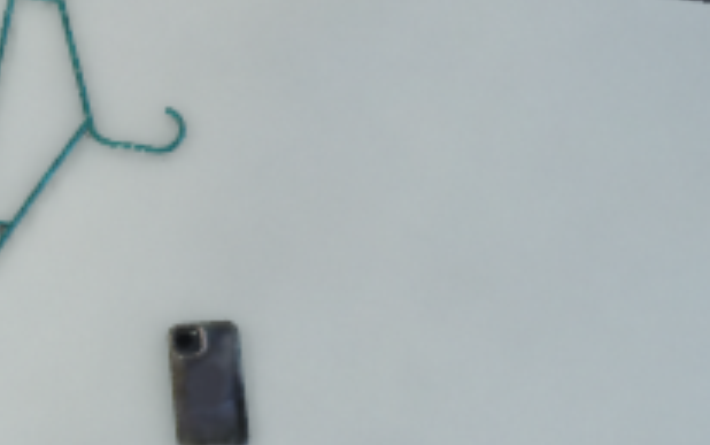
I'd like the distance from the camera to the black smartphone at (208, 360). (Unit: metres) Roughly 4.03 metres
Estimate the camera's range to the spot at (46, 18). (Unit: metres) Roughly 4.22 metres
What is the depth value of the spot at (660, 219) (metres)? Roughly 4.15 metres
